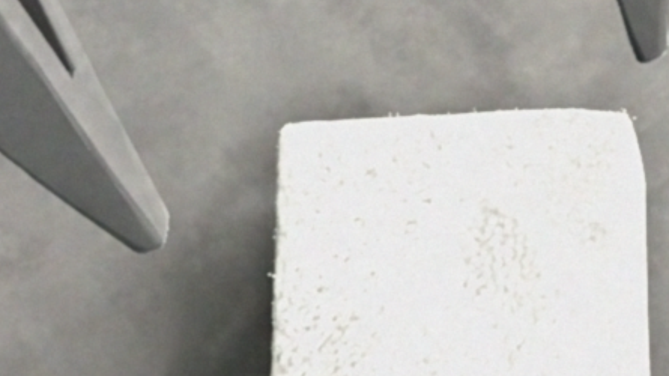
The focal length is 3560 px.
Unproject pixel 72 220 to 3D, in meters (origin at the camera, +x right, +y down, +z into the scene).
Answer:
(-0.045, 0.006, 0.609)

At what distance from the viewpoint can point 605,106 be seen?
60.2 cm

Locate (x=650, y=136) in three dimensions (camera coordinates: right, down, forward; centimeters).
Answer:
(5.3, -0.9, 59.9)

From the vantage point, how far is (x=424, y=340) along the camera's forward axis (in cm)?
55.6

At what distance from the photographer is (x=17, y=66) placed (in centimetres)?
46.5

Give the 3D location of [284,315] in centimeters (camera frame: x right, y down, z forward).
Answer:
(-0.8, 2.0, 56.2)

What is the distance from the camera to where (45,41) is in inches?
18.70

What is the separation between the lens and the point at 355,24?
61.7 cm

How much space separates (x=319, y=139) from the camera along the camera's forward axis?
1.883 feet

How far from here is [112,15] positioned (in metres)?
0.63

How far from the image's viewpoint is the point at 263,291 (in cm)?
59.8

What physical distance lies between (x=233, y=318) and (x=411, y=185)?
0.154 feet

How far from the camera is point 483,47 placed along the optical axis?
0.61 metres
